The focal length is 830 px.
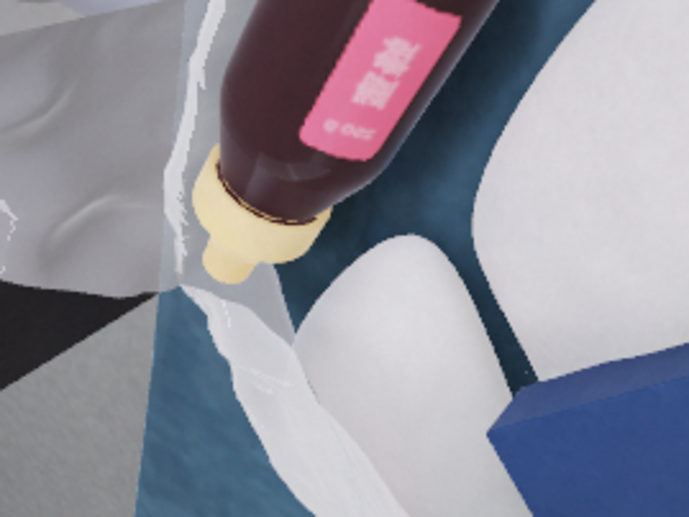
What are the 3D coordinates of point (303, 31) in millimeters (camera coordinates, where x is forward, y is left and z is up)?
(210, 10, 57)

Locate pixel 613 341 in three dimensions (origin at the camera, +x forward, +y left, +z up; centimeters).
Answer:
(21.8, -7.3, -2.2)

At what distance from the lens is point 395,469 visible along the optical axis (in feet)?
0.888

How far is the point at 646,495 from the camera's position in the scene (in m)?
0.201

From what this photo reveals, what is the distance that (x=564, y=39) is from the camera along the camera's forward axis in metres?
0.227

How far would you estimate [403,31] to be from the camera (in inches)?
7.97

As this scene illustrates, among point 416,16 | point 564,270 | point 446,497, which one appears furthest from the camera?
point 446,497

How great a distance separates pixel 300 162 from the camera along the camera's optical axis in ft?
0.759

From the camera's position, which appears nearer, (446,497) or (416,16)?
(416,16)

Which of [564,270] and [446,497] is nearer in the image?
[564,270]

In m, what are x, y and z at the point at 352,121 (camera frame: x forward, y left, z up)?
(0.222, -0.002, 0.036)

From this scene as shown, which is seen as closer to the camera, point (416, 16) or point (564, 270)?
point (416, 16)

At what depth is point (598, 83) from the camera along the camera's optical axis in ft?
0.689

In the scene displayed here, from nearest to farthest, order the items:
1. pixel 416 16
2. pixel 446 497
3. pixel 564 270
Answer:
pixel 416 16 → pixel 564 270 → pixel 446 497

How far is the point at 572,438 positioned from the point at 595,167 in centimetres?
7.1

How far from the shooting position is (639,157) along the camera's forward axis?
0.198 metres

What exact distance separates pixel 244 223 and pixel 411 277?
55 mm

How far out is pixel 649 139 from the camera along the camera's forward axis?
196 millimetres

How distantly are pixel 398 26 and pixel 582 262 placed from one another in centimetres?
7.9

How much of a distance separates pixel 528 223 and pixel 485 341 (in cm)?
5.1

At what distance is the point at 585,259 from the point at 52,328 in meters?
0.394

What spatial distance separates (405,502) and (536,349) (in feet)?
0.225

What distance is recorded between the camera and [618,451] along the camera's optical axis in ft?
0.659
